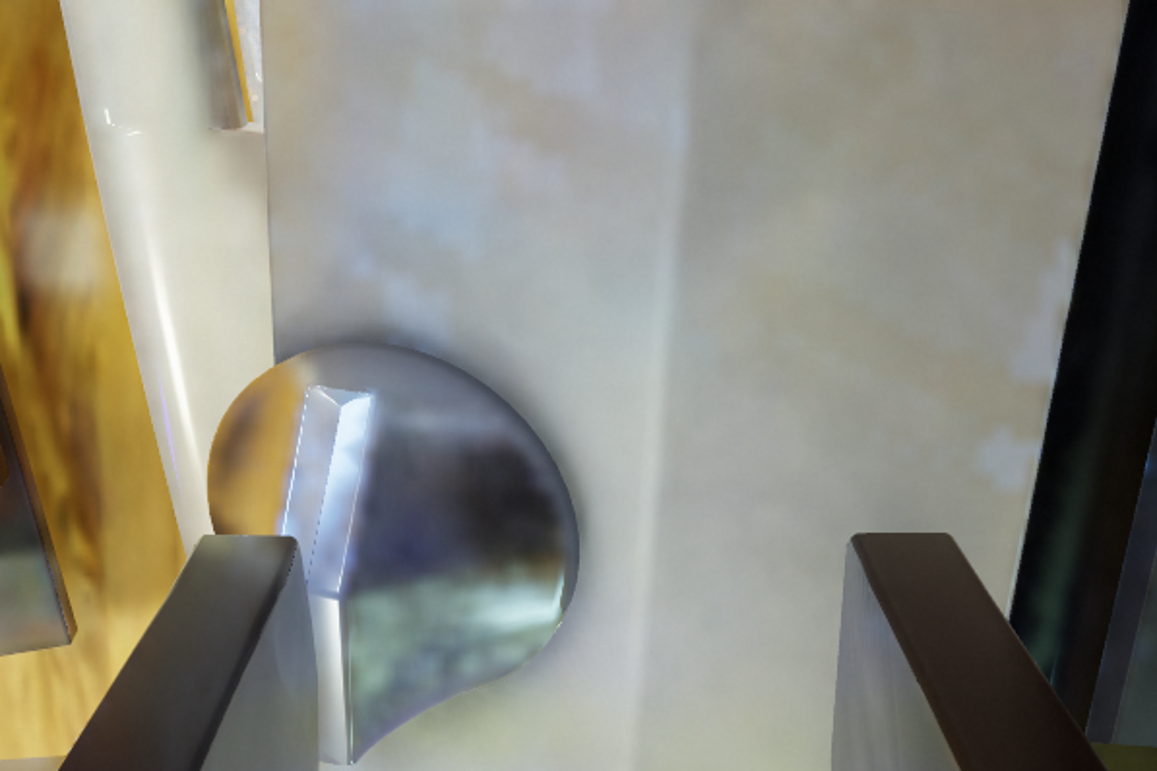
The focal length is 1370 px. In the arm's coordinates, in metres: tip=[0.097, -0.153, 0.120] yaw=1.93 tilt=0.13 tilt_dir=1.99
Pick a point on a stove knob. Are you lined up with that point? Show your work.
Stove knob: at (427, 618)
Spot straight below the gripper: (493, 396)
Offset right in the image ≈ -0.010 m
Offset up in the image ≈ -0.023 m
Image right, in the arm's axes = (cos(yaw), sin(yaw)) = (cos(1.93), sin(1.93)) = (-0.352, 0.936)
Image up, in the arm's axes = (-sin(yaw), cos(yaw)) = (-0.936, -0.352)
Move = offset right × image right + offset up × image up = -0.010 × (-0.352, 0.936) + (-0.023) × (-0.936, -0.352) = (0.025, -0.001) m
Goal = tip + move = (0.097, -0.153) + (0.025, -0.001) = (0.122, -0.154) m
Length of the move = √(0.025² + (-0.001)²) = 0.025 m
Lined up (within 0.02 m)? 0.025 ≥ 0.02, so no
